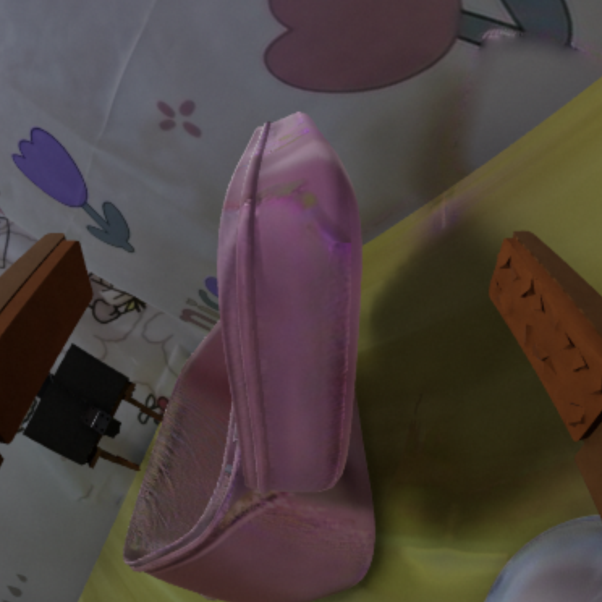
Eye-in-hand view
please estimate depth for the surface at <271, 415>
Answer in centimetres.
10.9 centimetres
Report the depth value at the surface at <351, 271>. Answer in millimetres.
89 millimetres
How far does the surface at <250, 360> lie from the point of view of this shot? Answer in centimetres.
9.5 centimetres
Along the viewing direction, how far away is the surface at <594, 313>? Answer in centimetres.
4.8 centimetres
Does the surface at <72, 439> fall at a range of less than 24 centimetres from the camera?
no
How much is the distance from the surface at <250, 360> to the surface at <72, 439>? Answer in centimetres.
48.8 centimetres
